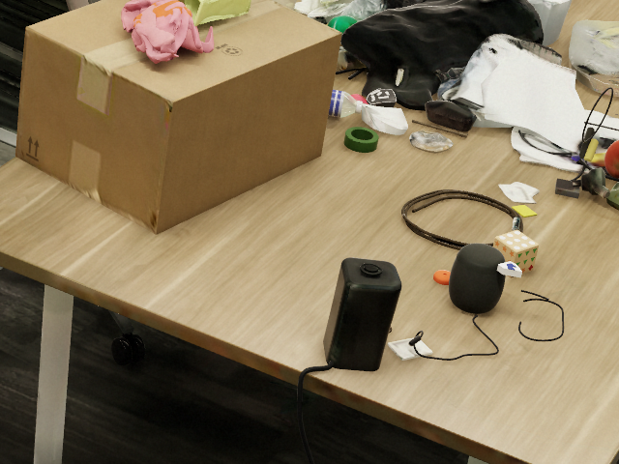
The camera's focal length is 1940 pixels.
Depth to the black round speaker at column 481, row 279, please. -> about 3.24 m
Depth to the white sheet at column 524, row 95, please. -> about 3.93 m
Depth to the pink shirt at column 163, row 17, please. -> about 3.34 m
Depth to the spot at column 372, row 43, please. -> about 4.01 m
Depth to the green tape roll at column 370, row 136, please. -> about 3.76 m
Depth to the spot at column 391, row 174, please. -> about 3.67 m
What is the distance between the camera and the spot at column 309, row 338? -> about 3.15 m
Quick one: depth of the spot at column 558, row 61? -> about 4.05 m
